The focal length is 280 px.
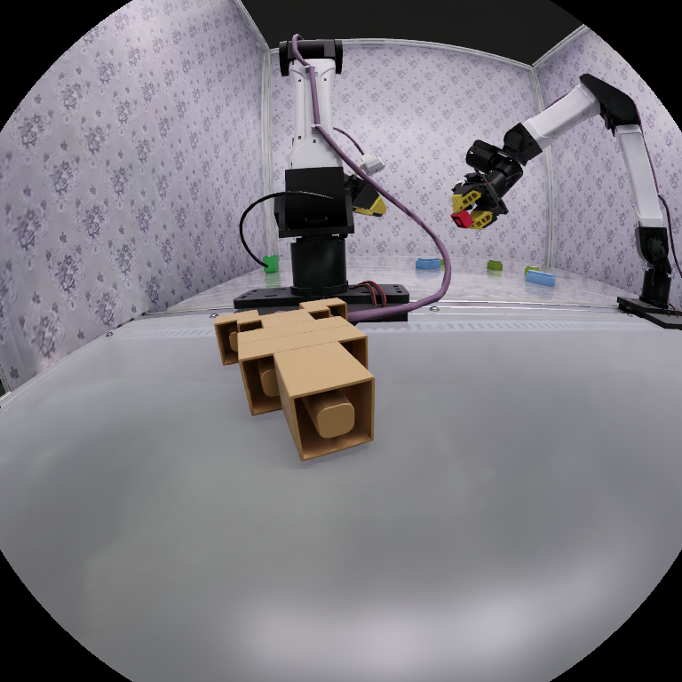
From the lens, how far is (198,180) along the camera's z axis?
1.643 ft

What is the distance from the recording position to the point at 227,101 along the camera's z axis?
540 mm

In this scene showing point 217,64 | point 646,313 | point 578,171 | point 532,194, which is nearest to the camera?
point 646,313

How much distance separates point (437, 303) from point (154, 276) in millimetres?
465

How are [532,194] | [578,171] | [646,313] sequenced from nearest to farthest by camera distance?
[646,313]
[578,171]
[532,194]

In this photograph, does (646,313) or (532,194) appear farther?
(532,194)

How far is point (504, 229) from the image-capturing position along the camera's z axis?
95.2 centimetres

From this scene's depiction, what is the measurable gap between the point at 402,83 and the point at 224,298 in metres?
1.122

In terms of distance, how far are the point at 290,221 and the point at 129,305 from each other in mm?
297

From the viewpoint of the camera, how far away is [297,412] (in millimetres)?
129

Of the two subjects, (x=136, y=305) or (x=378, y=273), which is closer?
(x=136, y=305)

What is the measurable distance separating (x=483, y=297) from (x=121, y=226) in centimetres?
55.8

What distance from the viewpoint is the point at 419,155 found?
2.879 feet

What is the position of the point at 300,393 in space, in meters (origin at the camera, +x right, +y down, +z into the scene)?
(-0.013, 0.018, 0.090)

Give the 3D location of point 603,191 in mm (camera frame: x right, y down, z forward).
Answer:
(921, -525, 544)

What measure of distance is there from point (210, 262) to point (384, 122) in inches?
33.78

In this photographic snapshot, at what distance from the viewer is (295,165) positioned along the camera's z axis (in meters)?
0.263

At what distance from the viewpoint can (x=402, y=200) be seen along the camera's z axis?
3.130 ft

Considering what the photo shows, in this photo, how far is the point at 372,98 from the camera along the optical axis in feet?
2.599

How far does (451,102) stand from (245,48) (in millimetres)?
826

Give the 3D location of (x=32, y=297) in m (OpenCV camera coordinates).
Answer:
(-0.350, -0.050, 0.166)

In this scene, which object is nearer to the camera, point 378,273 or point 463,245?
point 378,273

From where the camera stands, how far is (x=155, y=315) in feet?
1.203
